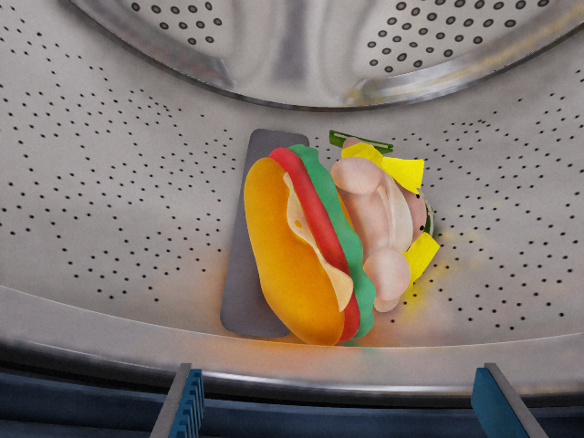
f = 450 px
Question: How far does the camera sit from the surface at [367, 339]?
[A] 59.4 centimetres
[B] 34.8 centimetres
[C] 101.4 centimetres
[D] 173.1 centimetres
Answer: B

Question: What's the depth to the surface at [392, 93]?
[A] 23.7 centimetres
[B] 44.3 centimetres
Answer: B

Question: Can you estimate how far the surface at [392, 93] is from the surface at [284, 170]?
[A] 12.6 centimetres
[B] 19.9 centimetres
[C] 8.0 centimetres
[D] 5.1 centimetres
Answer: B

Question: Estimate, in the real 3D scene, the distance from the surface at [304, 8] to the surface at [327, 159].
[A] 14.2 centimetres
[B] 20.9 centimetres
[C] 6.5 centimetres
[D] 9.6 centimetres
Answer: A

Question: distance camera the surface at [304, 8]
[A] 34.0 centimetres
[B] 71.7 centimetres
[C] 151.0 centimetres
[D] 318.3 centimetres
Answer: A

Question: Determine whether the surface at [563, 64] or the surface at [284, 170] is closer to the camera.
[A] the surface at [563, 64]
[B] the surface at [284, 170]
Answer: B

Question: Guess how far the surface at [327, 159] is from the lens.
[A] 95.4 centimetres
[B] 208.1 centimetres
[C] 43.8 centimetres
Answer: C

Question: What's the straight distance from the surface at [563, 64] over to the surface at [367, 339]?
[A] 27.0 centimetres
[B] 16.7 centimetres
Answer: A

